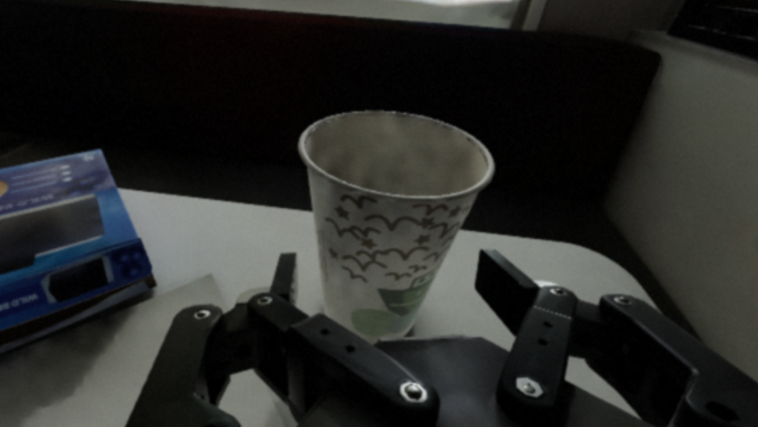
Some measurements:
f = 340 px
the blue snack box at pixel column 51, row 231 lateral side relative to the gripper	Left
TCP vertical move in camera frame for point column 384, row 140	Up
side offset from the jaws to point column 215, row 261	10.9 centimeters left
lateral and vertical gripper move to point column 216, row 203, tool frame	12.4 centimeters left and 1.2 centimeters down
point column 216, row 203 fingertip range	19.4 centimeters
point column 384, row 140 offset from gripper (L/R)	0.7 centimeters right
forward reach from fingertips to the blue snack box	4.6 centimeters
